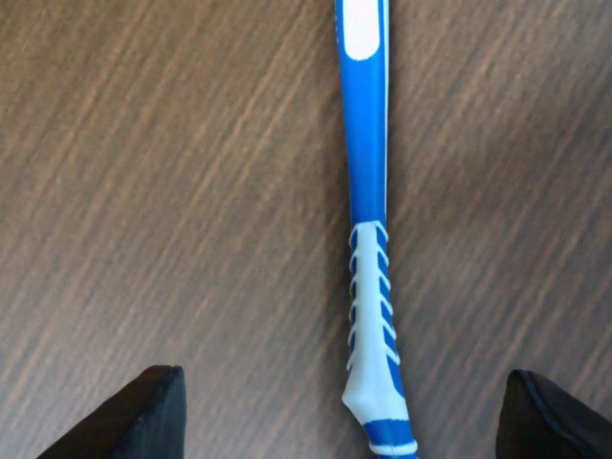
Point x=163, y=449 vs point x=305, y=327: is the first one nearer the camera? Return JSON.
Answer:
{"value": true}
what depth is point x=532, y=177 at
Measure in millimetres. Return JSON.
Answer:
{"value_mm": 137}
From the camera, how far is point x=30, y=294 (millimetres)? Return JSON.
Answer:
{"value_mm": 152}
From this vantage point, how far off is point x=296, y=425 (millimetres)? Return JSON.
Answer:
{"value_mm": 142}
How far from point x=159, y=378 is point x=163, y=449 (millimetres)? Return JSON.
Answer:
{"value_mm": 8}
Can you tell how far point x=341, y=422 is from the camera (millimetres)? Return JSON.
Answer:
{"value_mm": 140}
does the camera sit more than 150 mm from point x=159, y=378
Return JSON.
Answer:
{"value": false}
